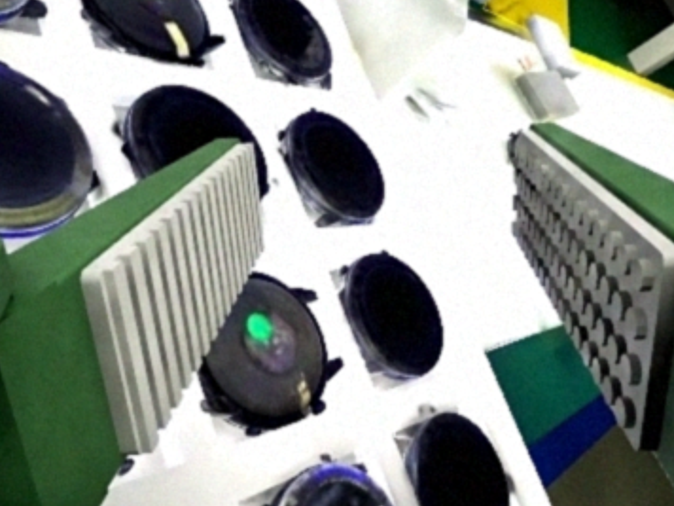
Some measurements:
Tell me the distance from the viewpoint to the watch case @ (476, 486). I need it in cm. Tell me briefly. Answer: 22.0 centimeters, roughly.
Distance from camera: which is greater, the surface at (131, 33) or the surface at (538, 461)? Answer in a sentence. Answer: The surface at (538, 461) is the farther one.
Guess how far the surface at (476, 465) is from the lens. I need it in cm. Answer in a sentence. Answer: I'd estimate 22.5 centimeters.
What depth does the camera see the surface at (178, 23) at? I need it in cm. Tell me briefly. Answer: Roughly 22.4 centimeters from the viewpoint.
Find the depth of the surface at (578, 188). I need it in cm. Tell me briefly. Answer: Estimated at 8.0 centimeters.
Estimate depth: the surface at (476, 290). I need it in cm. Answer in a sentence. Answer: It's 37.6 centimeters away.
